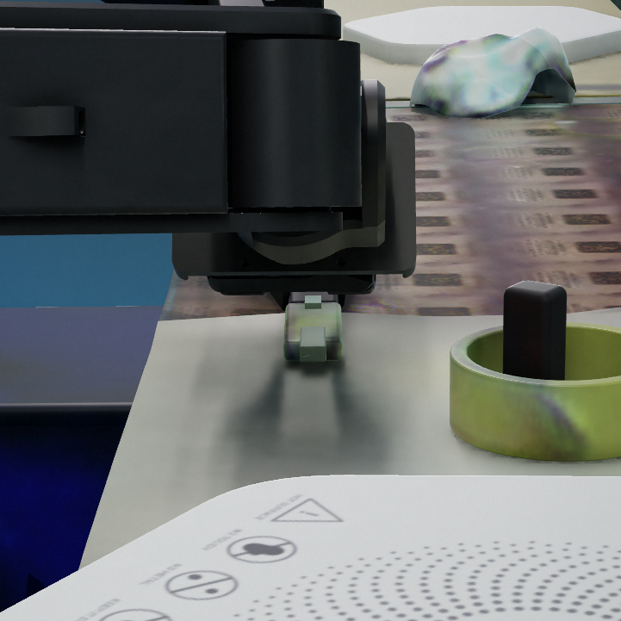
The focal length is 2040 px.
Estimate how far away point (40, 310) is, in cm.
214.9
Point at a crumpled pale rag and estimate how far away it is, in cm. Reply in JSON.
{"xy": [459, 77], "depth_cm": 152.9}
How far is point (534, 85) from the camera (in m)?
1.589
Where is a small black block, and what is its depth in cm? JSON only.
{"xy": [543, 307], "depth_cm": 83.3}
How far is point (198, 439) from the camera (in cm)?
84.8
